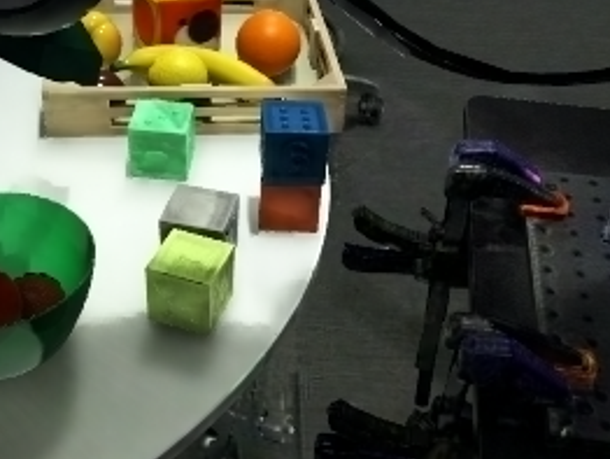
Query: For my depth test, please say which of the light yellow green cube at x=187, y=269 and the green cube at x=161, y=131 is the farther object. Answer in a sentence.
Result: Of the two, the light yellow green cube at x=187, y=269 and the green cube at x=161, y=131, the farther is the green cube.
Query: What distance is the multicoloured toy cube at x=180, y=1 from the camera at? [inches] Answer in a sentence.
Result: The multicoloured toy cube at x=180, y=1 sits 38.2 inches from the camera.
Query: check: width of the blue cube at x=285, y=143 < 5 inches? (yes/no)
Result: yes
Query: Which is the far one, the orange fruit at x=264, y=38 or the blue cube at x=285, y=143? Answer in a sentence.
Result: For the orange fruit at x=264, y=38 versus the blue cube at x=285, y=143, the deeper object is the orange fruit.
